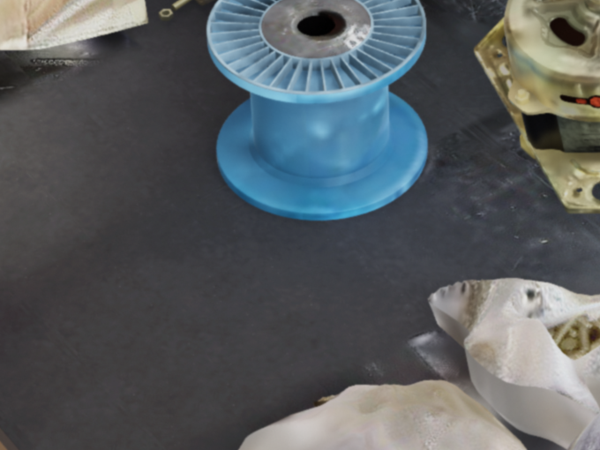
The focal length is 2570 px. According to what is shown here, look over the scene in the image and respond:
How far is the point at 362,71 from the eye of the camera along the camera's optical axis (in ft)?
4.690

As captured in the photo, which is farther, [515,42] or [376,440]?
[515,42]

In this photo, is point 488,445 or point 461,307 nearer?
point 488,445

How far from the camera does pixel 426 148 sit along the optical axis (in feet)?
4.940

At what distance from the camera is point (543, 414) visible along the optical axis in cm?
131.0

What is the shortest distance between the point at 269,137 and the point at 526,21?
160 mm

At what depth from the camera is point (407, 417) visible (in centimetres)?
128.4

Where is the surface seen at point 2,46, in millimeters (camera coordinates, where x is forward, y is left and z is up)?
(1604, 186, 111)

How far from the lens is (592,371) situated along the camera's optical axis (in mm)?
1310

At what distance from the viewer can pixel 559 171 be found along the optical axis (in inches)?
57.71

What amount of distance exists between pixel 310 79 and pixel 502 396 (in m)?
0.222

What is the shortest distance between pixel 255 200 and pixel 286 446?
0.769 ft

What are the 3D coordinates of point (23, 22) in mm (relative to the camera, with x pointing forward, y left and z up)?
(1603, 172, 126)

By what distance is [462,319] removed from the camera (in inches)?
53.63

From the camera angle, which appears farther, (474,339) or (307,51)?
(307,51)

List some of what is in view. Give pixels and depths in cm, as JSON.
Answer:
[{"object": "blue spool", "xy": [329, 93], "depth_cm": 140.9}]

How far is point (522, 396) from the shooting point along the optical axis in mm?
1306

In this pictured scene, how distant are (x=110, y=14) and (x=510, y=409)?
0.422 meters
